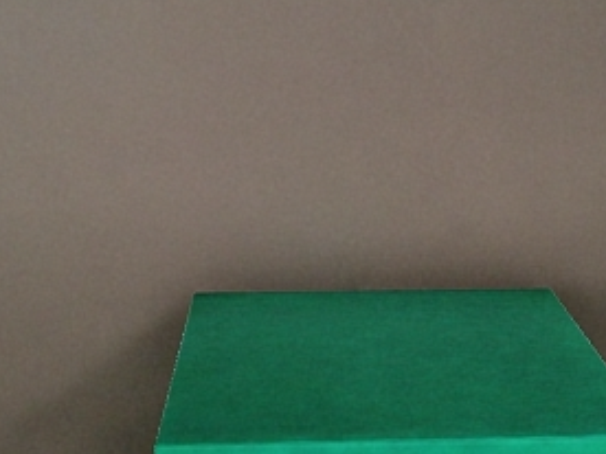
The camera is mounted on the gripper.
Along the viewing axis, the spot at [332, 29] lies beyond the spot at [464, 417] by 3.6 cm.
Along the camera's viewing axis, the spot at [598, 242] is 16.1 cm out.
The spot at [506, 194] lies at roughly 15.9 cm from the camera.
